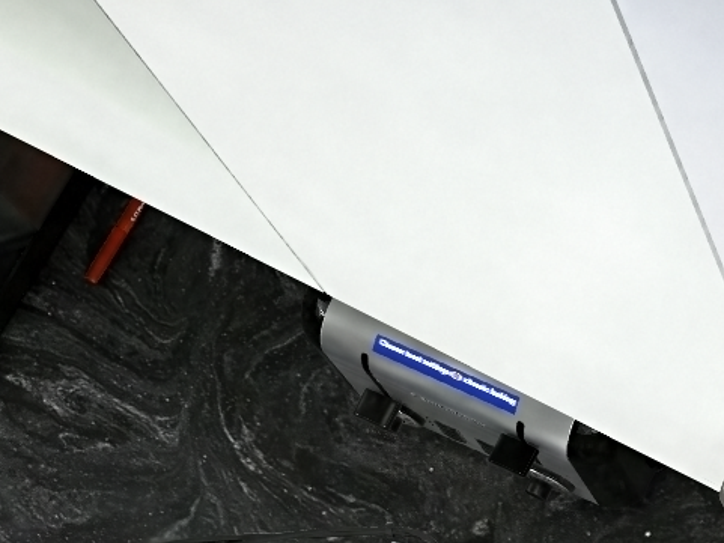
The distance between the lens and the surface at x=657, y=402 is 6 feet.
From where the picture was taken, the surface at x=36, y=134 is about 7 feet away.
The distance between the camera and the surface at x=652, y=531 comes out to 8 feet.
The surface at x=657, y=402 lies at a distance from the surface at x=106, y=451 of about 3 feet.
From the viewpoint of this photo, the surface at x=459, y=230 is 6 feet away.
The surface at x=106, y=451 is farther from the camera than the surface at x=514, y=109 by 4 feet.
